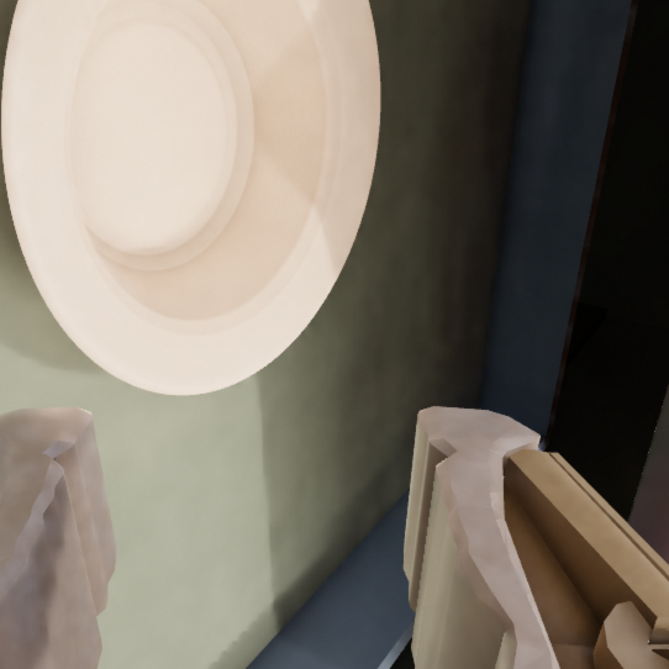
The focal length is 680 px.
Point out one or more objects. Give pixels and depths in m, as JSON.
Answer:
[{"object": "white bowl", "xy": [189, 241], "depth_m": 0.247}]

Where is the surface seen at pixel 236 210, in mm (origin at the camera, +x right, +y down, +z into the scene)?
(-37, -47, 257)

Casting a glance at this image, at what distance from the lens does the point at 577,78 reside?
456 mm

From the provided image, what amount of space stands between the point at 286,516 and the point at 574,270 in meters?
0.283

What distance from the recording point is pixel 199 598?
1.043ft

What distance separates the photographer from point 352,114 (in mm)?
251

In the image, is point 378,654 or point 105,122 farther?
point 378,654

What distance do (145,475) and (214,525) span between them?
2.45 inches

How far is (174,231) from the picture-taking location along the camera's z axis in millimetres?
240

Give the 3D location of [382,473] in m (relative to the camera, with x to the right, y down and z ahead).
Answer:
(0.032, 0.095, 0.462)

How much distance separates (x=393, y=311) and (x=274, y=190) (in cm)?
16.7

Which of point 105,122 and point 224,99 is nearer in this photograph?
point 105,122

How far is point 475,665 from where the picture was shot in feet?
0.196

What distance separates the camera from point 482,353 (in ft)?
1.863

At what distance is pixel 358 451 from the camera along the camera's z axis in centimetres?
42.2

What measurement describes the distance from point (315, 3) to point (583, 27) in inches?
11.26

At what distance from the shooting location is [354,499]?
437mm

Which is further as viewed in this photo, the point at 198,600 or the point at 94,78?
the point at 198,600
